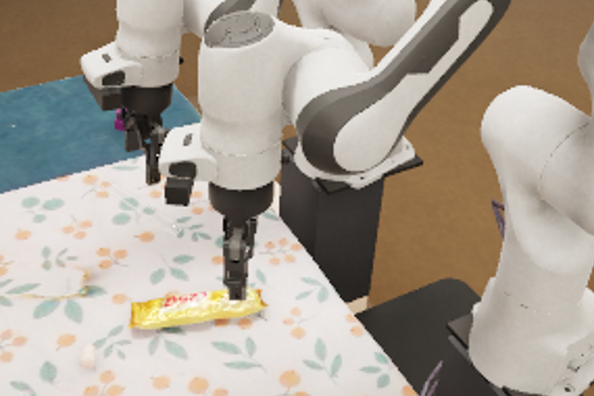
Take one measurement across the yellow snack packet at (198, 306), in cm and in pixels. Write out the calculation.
Actual span: about 18.6 cm
Endpoints: (131, 315), (262, 298)
Apparent span = sqrt((262 - 131)^2 + (315 - 298)^2) = 132 px
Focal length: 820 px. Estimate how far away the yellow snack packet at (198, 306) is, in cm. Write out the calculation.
Depth = focal length * actual span / apparent span = 820 * 18.6 / 132 = 115.5 cm
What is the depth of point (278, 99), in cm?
83.2
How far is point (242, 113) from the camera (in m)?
0.812
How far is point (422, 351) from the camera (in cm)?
182.2
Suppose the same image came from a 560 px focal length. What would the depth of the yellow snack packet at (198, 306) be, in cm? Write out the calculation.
Depth = focal length * actual span / apparent span = 560 * 18.6 / 132 = 78.9 cm
